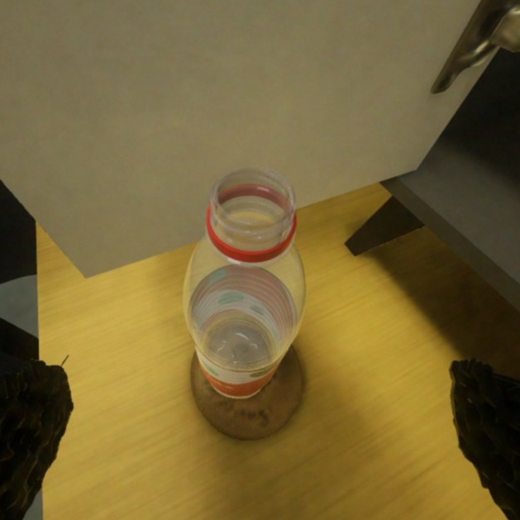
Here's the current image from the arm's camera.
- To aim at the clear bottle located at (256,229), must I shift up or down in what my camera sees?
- up
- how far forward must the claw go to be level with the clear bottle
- ~1.7 cm
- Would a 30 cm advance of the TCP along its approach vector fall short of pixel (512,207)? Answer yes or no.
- no
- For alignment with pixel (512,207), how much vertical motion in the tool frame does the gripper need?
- up by 3.0 cm
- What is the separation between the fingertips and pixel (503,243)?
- ~21.9 cm
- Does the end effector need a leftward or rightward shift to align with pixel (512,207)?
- right
